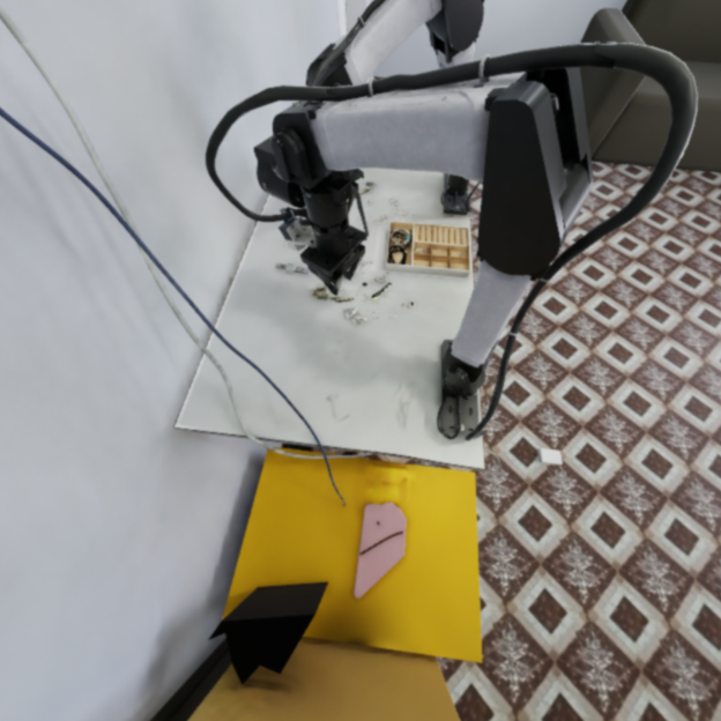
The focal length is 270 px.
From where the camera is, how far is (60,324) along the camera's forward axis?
1.194 feet

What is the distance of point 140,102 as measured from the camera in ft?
1.379

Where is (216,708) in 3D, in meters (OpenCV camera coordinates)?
(-0.247, 0.608, 0.516)

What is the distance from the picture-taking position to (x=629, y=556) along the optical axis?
1.036 metres

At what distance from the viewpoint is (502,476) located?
116.8cm

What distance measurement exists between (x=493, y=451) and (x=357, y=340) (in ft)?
3.162

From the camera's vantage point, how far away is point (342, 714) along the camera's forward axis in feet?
1.727

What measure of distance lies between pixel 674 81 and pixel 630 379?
5.637ft

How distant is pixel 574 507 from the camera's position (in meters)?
1.109

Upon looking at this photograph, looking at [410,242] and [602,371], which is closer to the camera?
[410,242]

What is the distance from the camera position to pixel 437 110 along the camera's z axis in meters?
0.195

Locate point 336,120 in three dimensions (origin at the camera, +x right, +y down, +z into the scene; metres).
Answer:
(-0.020, -0.222, 0.247)

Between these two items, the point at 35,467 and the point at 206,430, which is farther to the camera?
the point at 206,430

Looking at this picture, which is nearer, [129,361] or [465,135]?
[465,135]

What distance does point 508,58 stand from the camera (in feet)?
0.547

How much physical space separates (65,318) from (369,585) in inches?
34.03

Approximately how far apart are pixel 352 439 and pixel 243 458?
537 mm
